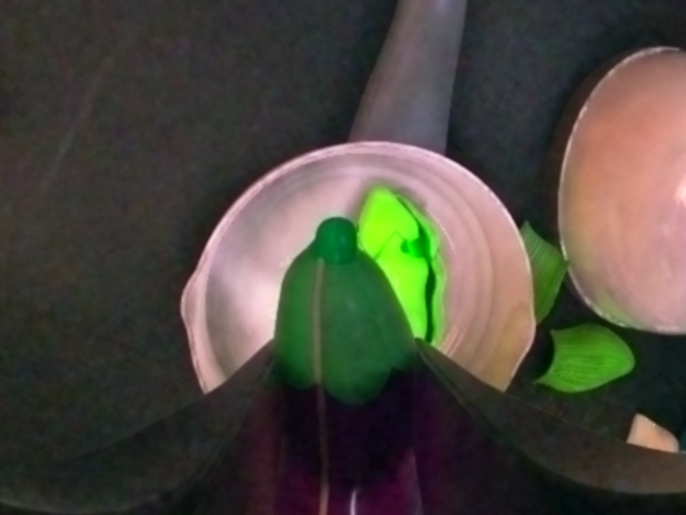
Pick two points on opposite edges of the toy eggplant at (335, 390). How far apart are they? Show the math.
Actual size ≈ 2.6 cm
Opposite edges: (281, 390), (413, 390)
Size in the image = 413 - 281 = 132 px
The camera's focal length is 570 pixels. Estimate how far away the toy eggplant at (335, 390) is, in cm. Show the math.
Distance = focal length · actual size / size in the image = 570 · 2.6 / 132 = 11.2 cm
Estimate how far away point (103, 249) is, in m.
0.187
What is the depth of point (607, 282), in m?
0.191
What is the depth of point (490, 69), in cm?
20.3
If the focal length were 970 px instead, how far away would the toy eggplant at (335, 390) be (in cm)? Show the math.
Distance = focal length · actual size / size in the image = 970 · 2.6 / 132 = 19.1 cm
